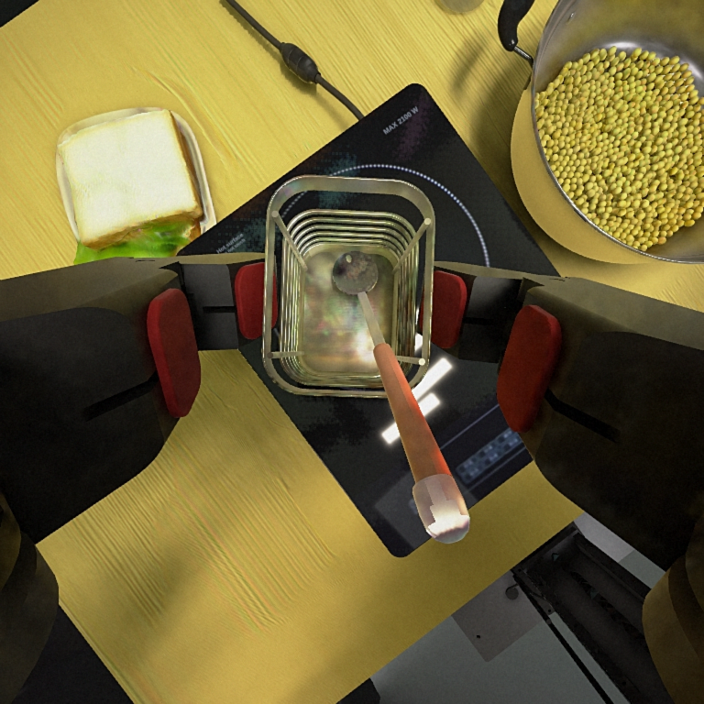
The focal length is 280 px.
the black power cord at [297, 59] to the wire basket at [344, 350] dist - 29.4 centimetres
the ladle at [413, 432] vs pixel [499, 255] nearer - The ladle at [413, 432]
point-to-point distance the bread slice at [146, 159]–the ladle at [413, 432] - 34.1 centimetres
viewer distance to the wire basket at [344, 350] - 21.8 centimetres
depth at the black power cord at [297, 59] - 27.8 centimetres
